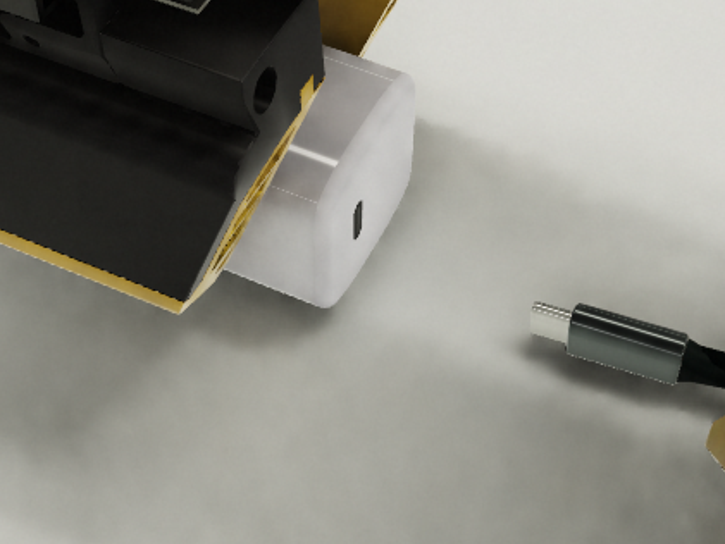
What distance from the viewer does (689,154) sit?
0.875ft

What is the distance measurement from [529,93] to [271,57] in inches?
4.54

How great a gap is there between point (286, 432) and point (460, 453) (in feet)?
0.09

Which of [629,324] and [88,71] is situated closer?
[88,71]

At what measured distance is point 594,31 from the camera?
0.945 ft

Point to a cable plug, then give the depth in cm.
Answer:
(684, 358), 22.5 cm

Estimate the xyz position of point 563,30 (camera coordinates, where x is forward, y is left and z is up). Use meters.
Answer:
(0.288, -0.042, 0.050)

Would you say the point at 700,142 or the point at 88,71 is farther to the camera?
the point at 700,142

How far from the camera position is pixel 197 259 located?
19.0cm

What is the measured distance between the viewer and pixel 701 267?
25.0 centimetres

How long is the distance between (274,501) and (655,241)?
0.09 meters

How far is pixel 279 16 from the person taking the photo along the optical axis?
0.17m

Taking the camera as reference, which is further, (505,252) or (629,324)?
(505,252)

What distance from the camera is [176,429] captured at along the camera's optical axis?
0.23 meters

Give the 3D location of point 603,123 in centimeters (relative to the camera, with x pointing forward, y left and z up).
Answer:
(27.2, -4.7, 2.9)

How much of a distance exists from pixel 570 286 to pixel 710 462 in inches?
1.59

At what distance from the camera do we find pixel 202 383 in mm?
236

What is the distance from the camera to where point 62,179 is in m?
0.19
